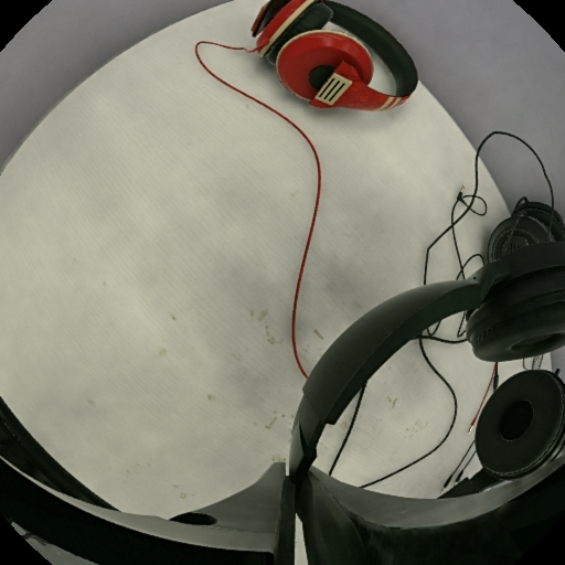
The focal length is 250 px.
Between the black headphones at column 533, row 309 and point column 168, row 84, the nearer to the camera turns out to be the black headphones at column 533, row 309.
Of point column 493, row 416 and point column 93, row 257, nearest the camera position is point column 493, row 416.
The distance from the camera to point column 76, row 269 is 17.3cm.
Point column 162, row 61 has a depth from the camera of 17.8cm.
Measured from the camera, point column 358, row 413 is 22.8cm away.
